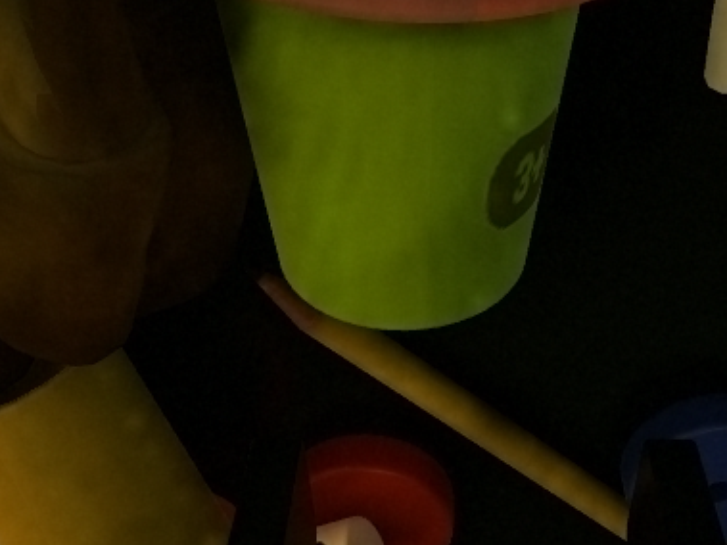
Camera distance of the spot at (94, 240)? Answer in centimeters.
11.2
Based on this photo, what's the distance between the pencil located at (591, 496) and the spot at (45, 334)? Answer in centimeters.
11.5
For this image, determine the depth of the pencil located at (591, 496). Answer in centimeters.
18.0
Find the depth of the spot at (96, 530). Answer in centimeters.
14.7
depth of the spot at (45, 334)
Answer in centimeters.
11.4
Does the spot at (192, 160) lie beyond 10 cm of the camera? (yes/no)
yes
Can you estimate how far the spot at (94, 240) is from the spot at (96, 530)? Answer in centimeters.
5.8
